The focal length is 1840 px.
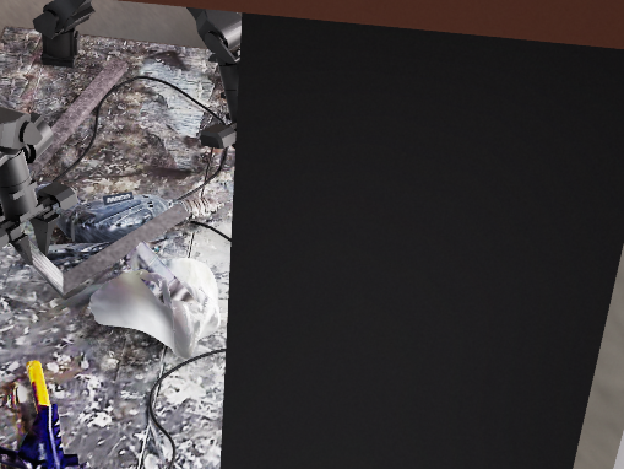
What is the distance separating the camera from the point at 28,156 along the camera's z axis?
9.604 feet

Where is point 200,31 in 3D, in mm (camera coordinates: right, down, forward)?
(-196, -356, 3222)

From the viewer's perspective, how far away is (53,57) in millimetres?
3554

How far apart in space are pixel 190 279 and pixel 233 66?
0.429 metres

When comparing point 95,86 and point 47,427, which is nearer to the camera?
point 47,427

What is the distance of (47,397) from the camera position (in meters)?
2.825

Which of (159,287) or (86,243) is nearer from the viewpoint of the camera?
(159,287)

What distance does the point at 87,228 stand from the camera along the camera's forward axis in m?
3.108

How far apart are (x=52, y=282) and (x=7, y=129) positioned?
288mm

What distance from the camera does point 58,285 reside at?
9.720ft

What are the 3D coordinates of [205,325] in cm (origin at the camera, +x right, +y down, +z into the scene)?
(-17.2, 14.7, 295.3)

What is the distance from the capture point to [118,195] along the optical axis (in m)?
3.156

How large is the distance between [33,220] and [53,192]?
0.186 feet

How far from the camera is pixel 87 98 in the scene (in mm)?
3456

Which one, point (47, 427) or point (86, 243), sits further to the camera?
point (86, 243)

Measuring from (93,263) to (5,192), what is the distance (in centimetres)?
20.6

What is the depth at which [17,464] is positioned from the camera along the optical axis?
2.725 meters

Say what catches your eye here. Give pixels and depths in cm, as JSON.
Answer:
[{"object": "flat metal strip", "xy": [57, 279], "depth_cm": 297.0}, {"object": "white plastic bag", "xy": [180, 332], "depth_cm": 288.4}]
